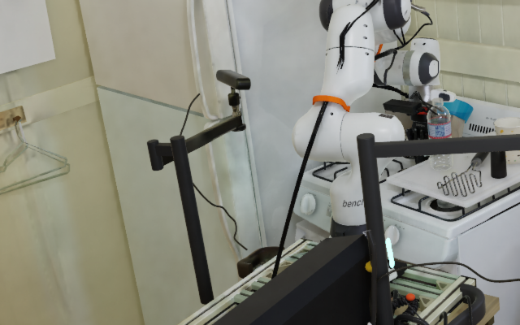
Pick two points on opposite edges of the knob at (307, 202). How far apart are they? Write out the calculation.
Physical span ≈ 6.1 cm
Endpoints: (307, 193), (307, 214)
Span in the image = 214 − 193 = 21 px
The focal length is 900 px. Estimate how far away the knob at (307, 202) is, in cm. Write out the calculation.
Depth = focal length × physical span ÷ span in the image = 900 × 6.1 ÷ 21 = 261.4 cm
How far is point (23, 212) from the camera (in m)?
3.055
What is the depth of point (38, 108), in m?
3.004
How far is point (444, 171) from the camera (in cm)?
243.5
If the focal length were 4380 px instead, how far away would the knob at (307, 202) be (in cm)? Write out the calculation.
Depth = focal length × physical span ÷ span in the image = 4380 × 6.1 ÷ 21 = 1272.3 cm
